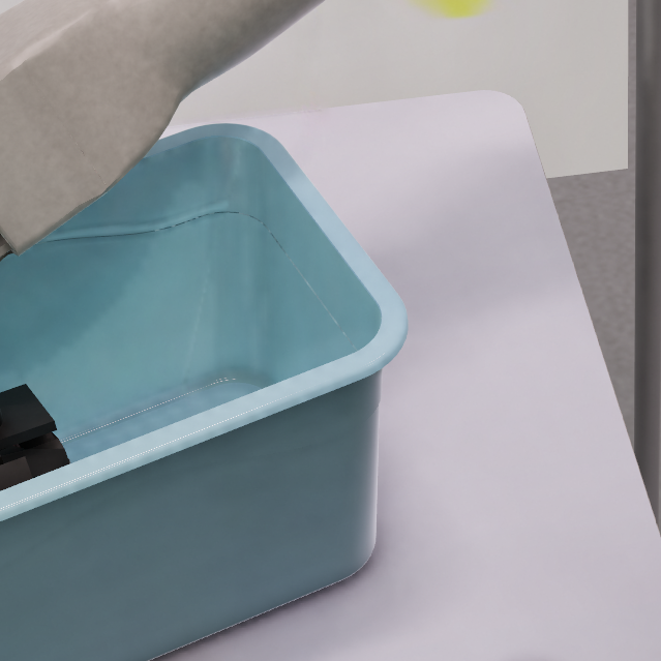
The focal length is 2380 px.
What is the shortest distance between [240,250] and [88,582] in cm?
25.8

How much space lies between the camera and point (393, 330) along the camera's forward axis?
124.8 cm

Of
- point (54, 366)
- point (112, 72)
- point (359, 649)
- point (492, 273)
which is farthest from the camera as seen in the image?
point (492, 273)

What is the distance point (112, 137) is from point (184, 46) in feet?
0.202

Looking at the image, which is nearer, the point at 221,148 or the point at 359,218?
the point at 221,148

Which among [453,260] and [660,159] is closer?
[453,260]

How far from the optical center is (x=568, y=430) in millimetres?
1439

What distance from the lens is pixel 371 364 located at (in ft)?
4.041

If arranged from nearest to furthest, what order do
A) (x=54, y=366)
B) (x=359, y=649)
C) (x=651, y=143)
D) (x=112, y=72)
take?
(x=112, y=72), (x=359, y=649), (x=54, y=366), (x=651, y=143)

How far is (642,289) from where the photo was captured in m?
1.904

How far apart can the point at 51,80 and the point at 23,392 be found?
0.199 meters

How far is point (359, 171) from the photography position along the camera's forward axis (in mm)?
1635

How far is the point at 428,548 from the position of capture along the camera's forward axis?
138.0cm

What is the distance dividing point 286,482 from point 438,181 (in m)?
0.397

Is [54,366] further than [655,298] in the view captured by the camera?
No

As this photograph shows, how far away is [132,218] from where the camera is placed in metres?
1.392

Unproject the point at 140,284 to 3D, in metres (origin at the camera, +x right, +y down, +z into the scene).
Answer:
(-0.114, -0.027, 1.422)

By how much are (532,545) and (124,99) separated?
1.163 ft

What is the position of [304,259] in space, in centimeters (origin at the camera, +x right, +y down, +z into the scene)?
(-1.5, -4.1, 135.5)

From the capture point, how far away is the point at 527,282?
153.9 cm

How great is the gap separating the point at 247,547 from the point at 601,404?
0.269 meters

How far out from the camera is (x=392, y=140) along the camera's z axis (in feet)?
5.437

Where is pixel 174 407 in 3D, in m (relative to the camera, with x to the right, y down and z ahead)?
(-0.097, 0.047, 1.477)
